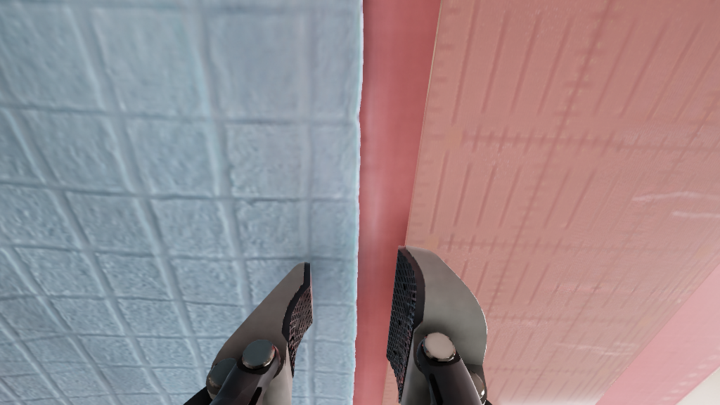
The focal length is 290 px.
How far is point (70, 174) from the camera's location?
11.6 cm

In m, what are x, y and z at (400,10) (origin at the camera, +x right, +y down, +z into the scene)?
(0.013, -0.061, 0.091)

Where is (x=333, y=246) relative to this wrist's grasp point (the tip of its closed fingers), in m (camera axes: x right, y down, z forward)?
(-0.009, -0.009, 0.006)

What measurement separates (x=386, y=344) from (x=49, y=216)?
18.1 cm

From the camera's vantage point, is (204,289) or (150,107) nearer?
(150,107)

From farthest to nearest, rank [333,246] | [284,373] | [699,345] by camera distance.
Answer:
[699,345] > [333,246] > [284,373]

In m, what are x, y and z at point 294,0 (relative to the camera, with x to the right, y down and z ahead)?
(-0.020, -0.060, 0.086)

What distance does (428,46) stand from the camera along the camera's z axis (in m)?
0.096

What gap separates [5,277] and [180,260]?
0.094 m

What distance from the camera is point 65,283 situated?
0.485 feet

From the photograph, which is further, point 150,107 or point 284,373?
point 150,107

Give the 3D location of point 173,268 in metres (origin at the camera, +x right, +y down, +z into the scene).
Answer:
(-0.092, 0.033, 0.142)

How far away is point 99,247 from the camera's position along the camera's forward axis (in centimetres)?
13.6

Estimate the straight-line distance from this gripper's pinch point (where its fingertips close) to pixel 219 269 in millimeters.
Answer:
68

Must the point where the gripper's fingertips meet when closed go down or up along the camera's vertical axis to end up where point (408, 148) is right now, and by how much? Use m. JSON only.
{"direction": "up", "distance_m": 0.051}

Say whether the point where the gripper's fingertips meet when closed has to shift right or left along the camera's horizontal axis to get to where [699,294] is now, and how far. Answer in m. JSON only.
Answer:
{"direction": "right", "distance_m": 0.184}

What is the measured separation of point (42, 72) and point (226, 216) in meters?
0.075

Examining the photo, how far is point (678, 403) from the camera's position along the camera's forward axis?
21.3 cm

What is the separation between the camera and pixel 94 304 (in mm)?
156

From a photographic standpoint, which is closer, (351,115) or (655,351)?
(351,115)

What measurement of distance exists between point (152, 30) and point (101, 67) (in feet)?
0.077

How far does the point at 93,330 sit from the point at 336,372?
0.474 ft

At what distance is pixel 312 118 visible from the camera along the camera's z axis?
10.4 cm

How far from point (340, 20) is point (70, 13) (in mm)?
83

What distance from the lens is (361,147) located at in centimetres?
11.4

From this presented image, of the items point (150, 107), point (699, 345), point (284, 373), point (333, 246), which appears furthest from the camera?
point (699, 345)

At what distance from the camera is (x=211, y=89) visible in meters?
0.099
